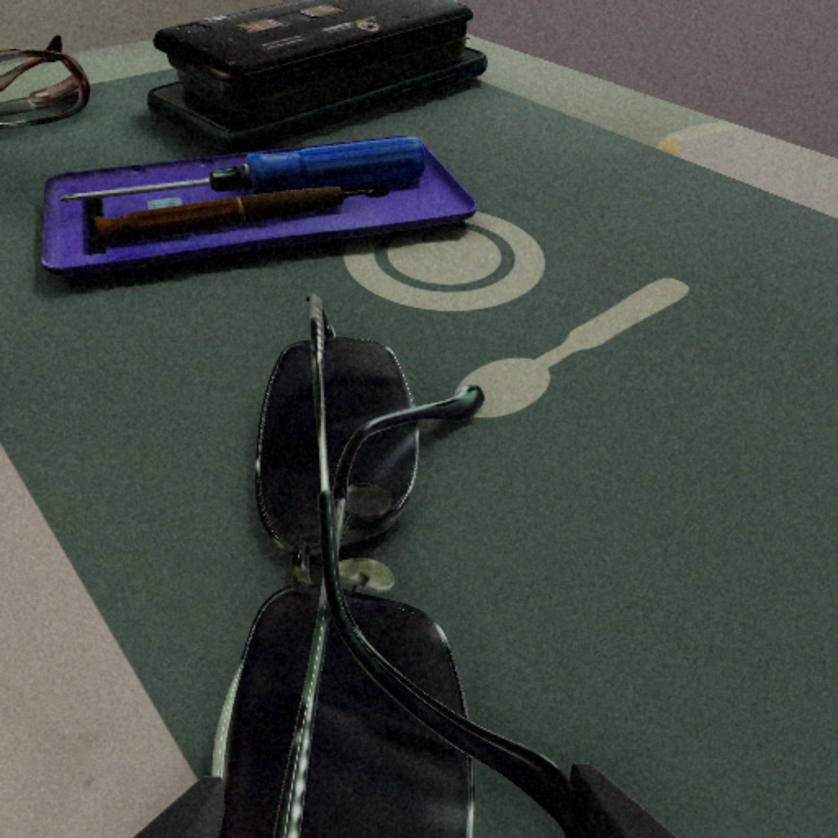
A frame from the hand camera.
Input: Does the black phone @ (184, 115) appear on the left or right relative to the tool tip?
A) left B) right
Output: A
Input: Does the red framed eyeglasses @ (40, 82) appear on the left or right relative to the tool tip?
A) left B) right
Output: A
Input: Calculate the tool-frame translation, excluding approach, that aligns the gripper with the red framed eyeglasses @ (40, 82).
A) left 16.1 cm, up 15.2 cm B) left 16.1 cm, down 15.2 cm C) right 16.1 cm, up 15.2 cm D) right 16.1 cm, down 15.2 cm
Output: A
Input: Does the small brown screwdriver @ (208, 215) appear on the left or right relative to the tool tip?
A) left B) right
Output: A
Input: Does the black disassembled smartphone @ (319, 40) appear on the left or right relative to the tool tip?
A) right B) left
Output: B
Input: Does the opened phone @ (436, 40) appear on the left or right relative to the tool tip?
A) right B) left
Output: A
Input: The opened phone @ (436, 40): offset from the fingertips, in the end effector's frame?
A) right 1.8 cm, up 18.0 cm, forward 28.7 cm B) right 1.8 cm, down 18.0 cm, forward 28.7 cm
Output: A
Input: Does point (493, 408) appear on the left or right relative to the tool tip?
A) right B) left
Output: A
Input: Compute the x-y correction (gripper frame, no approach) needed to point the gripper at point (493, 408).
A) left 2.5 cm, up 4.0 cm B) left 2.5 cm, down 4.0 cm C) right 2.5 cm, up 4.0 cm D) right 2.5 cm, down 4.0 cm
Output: C
